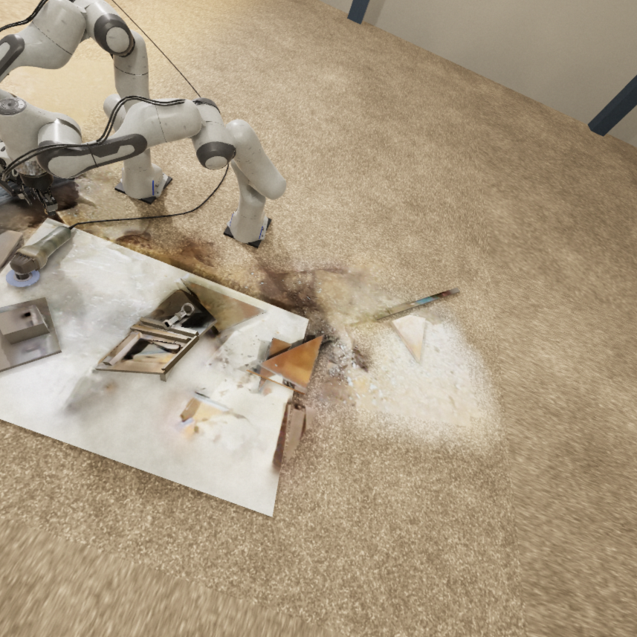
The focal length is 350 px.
Operator: For this photo, is the grey brown triangular plate at (224, 311) or the pale triangular plate at (404, 330) closer to the camera?
Robot: That would be the grey brown triangular plate.
Operator: what depth is the dark grey steel fixture at (20, 333) at
Robot: 103.6 cm.
Operator: How far from the pale triangular plate at (404, 330) is point (51, 198)?
Robot: It comes to 139.0 cm.
